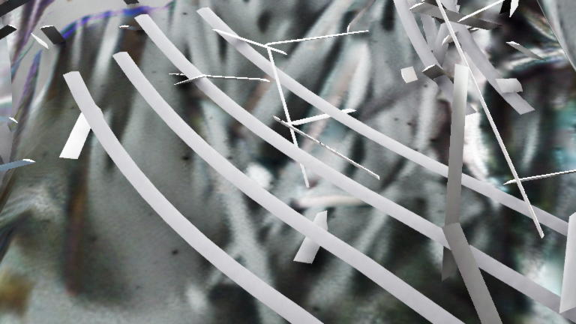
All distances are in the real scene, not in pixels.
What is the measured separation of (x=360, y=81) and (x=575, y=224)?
0.182 m

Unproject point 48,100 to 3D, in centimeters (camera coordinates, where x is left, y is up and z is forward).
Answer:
(12.6, 3.3, 54.6)

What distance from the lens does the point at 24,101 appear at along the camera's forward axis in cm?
56.9

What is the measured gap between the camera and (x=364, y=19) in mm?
594

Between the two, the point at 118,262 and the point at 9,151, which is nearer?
the point at 118,262

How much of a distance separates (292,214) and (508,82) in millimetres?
148

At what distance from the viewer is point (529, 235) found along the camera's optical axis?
0.437 meters

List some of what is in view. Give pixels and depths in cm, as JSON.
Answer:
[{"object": "light grey strip", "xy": [406, 294], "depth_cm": 38.6}]

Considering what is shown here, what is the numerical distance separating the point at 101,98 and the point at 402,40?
6.71 inches

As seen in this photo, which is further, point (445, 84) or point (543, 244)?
point (445, 84)

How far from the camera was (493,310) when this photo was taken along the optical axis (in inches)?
14.80

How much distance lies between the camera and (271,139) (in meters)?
0.471

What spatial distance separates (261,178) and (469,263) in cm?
13.5

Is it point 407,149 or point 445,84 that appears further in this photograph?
point 445,84

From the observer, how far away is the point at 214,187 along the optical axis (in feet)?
1.576

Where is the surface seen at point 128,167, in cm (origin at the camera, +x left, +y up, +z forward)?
(7.0, -0.2, 45.3)

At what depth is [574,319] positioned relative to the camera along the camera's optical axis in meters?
0.380

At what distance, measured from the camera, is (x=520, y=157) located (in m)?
0.491
